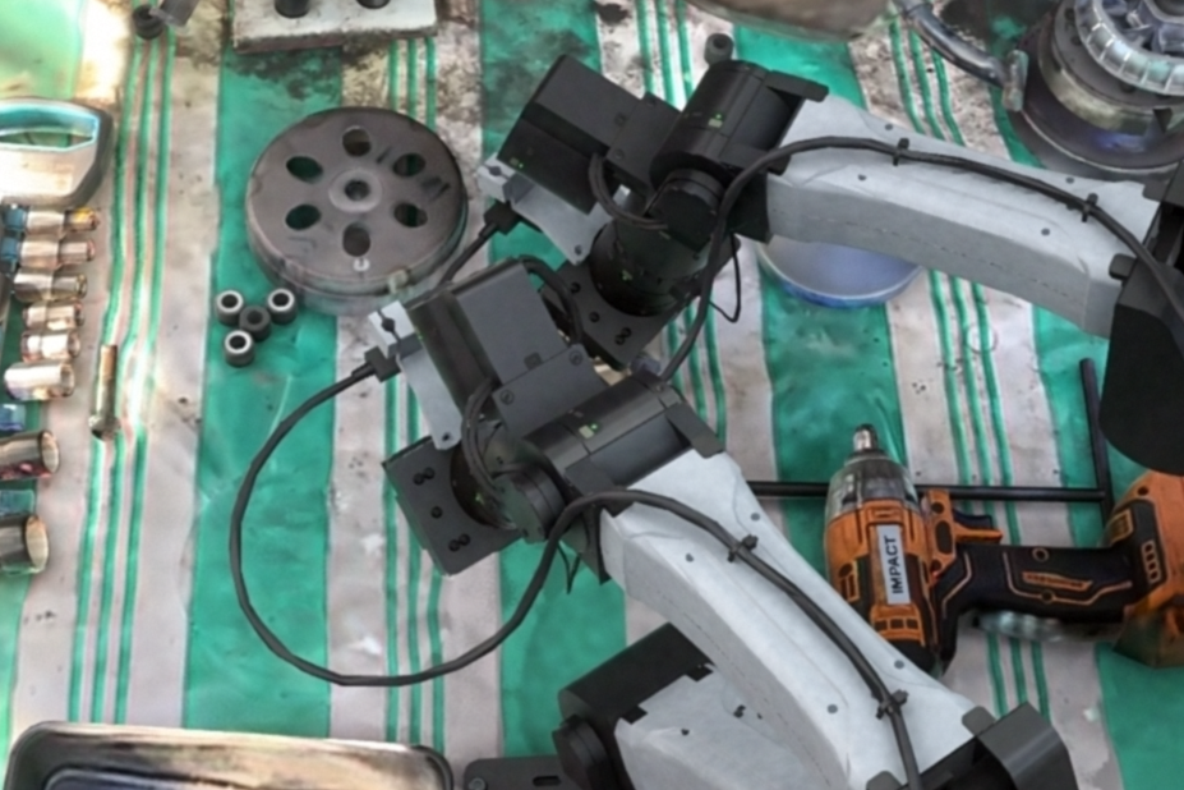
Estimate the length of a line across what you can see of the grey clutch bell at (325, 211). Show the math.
Real size ~ 13.6 cm
Edge pixels: (245, 211), (468, 211)
Size in the image = 468 - 245 = 223 px
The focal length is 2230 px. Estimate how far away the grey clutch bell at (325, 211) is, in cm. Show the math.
Depth = focal length * real size / size in the image = 2230 * 13.6 / 223 = 136.0 cm
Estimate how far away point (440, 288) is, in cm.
114.8
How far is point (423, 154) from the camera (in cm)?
138.6
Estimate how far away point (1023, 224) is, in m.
1.042
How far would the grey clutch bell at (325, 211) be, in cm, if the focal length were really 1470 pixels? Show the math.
Depth = focal length * real size / size in the image = 1470 * 13.6 / 223 = 89.7 cm
